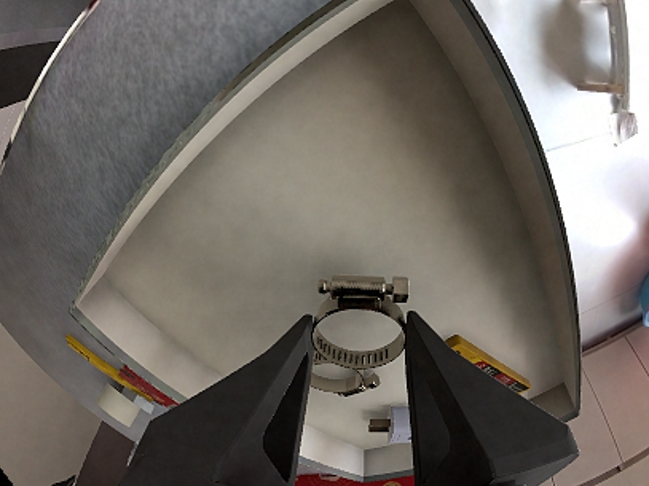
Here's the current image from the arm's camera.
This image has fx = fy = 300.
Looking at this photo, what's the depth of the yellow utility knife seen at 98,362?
It's roughly 22.6cm from the lens.
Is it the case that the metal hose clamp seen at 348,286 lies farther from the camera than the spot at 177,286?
No.
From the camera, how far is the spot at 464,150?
Somewhere near 9.0cm.
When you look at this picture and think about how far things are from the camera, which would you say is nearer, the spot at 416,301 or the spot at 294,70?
That would be the spot at 294,70.
